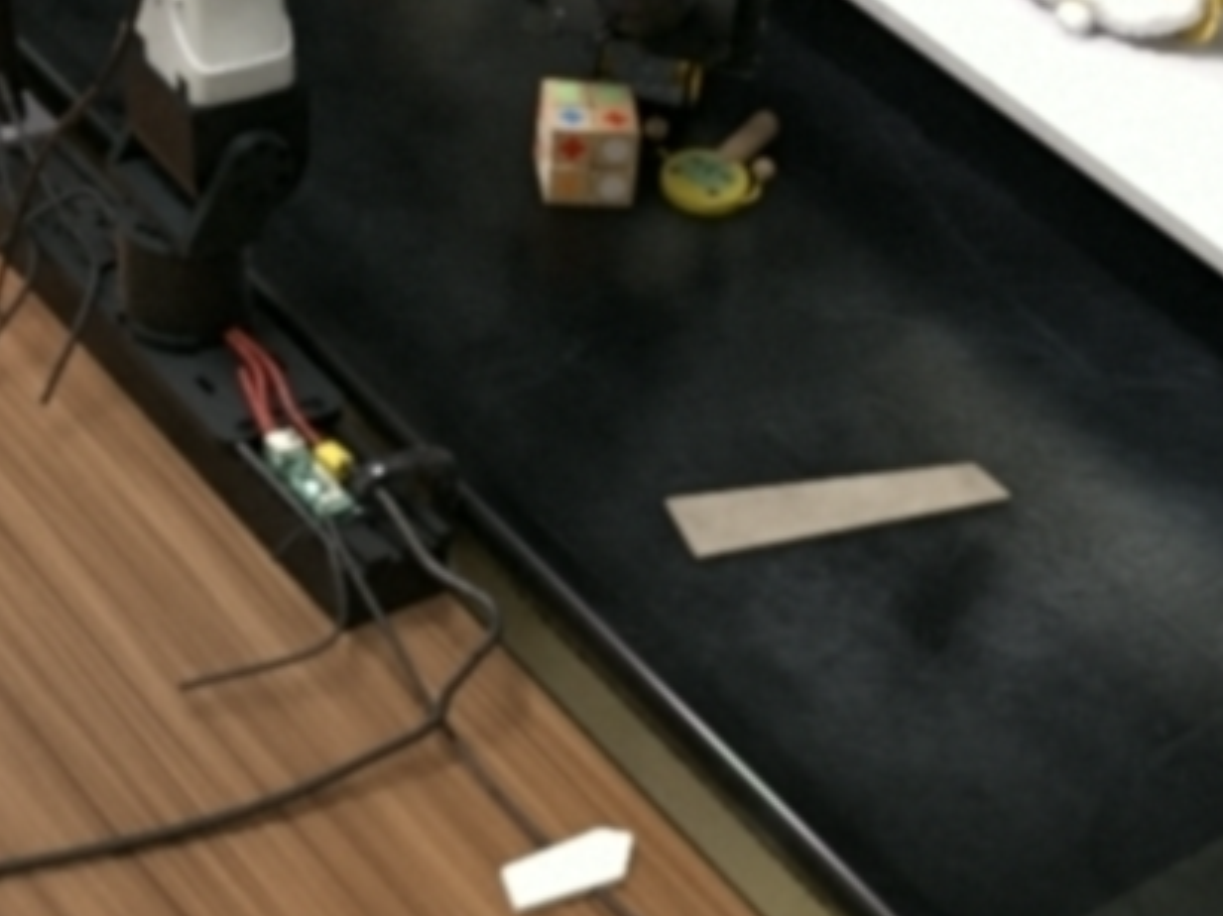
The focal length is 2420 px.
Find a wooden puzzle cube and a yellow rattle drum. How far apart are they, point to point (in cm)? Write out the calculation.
Wooden puzzle cube: at (569, 144), depth ~ 136.2 cm
Yellow rattle drum: at (724, 182), depth ~ 141.6 cm
Gap in the image plane ~ 8.4 cm
Depth gap = 141.6 - 136.2 = 5.4 cm
Total distance = sqrt(gap in the image plane**2 + depth gap**2) = sqrt(8.4**2 + 5.4**2) = 10.0 cm
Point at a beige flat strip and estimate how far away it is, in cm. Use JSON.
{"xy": [754, 530], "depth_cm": 121.5}
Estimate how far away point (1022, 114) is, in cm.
138.2
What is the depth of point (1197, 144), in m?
1.379
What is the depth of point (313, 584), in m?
1.172
